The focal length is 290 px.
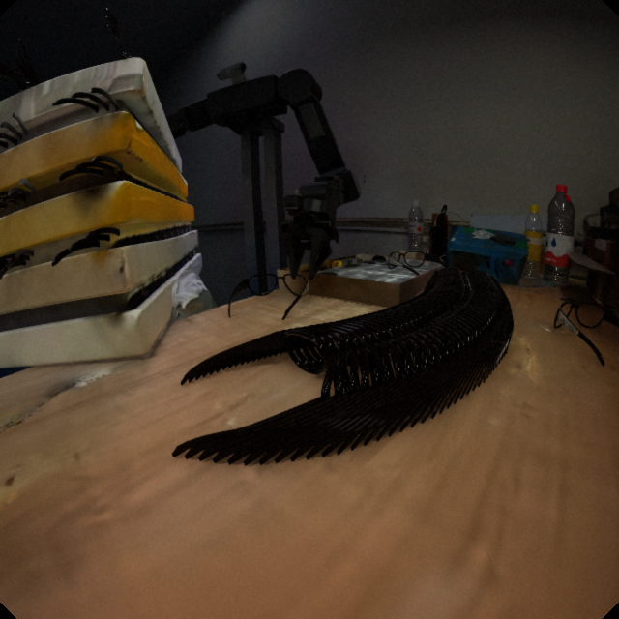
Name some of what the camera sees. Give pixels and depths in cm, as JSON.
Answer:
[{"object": "large water bottle", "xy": [558, 212], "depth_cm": 60.6}, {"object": "tray", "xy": [92, 263], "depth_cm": 28.5}]

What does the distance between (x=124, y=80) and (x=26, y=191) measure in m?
0.192

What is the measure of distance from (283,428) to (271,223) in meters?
0.916

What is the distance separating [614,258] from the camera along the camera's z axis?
1.352ft

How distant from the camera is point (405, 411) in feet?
0.717

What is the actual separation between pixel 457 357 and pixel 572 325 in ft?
0.853

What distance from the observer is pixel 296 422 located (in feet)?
0.646

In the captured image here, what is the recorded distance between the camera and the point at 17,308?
269mm

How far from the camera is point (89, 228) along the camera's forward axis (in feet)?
0.942

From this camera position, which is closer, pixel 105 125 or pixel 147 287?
pixel 105 125

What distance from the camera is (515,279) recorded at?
0.657 meters

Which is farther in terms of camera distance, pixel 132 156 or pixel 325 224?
pixel 325 224

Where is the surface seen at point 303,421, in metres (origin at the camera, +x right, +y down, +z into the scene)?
(-0.004, 0.079, 0.198)

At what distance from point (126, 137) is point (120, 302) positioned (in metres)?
0.215

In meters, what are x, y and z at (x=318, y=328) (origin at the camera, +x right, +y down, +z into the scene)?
(0.010, 0.020, 0.318)

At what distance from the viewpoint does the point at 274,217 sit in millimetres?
1004

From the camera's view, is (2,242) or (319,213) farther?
(319,213)

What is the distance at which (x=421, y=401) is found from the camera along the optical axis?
22.3 cm
